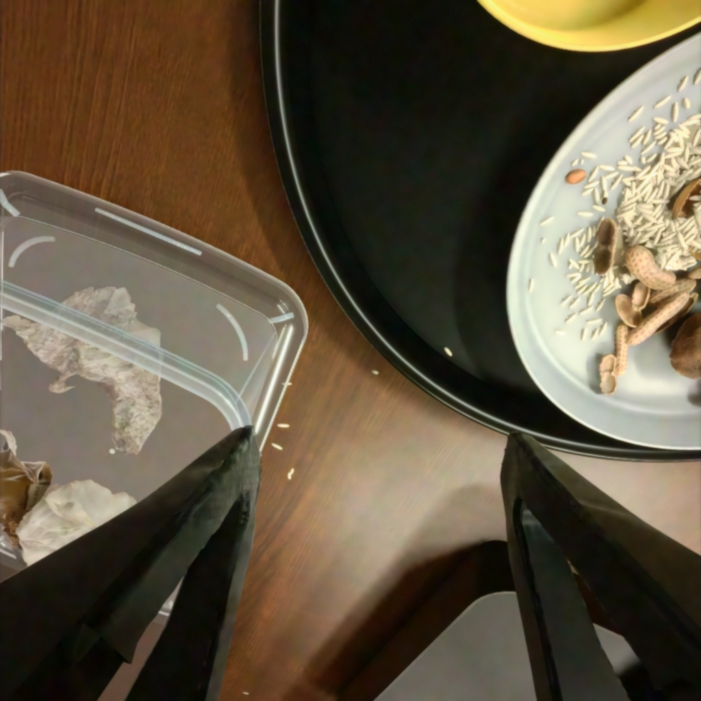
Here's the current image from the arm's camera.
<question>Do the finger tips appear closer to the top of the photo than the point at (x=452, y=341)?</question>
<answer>no</answer>
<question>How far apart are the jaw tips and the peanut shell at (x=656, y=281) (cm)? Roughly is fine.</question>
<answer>18</answer>
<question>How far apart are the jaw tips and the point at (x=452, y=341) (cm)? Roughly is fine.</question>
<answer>16</answer>
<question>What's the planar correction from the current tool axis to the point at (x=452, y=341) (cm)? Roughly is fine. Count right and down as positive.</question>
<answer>(4, 5)</answer>
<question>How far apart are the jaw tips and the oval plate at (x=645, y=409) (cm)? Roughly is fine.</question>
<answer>21</answer>
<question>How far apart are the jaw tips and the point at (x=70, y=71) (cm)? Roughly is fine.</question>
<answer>24</answer>
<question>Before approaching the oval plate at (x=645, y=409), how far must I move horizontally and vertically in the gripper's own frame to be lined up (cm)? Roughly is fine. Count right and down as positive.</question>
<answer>(14, 8)</answer>
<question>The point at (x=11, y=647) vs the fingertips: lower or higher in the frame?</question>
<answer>lower</answer>
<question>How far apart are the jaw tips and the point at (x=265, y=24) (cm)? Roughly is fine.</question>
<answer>17</answer>
